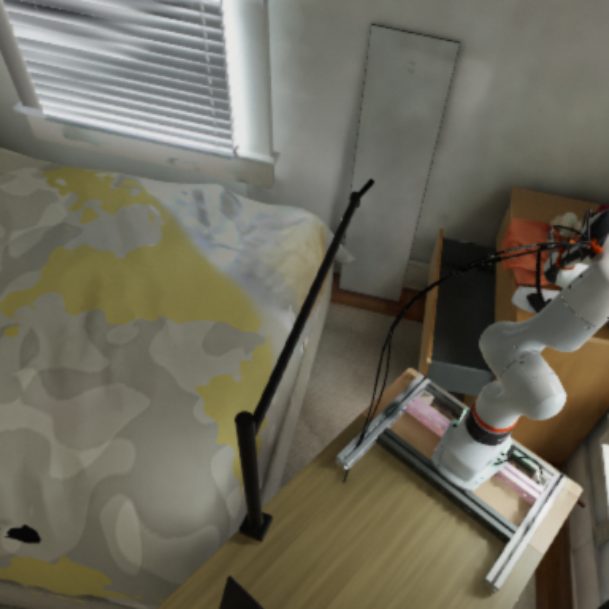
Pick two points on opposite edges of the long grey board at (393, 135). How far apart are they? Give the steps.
Physical size ≈ 120.8 cm
Edges: (360, 293), (415, 33)
Apparent size = √((415 - 360)² + (293 - 33)²) = 266 px
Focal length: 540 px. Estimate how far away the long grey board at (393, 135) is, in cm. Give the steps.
Distance from the camera = focal length × physical size / apparent size = 540 × 120.8 / 266 = 245.2 cm
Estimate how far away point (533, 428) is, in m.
2.231
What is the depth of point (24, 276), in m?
1.731
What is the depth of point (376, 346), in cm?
265.1
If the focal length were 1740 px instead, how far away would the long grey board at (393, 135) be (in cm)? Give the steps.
Distance from the camera = focal length × physical size / apparent size = 1740 × 120.8 / 266 = 790.2 cm
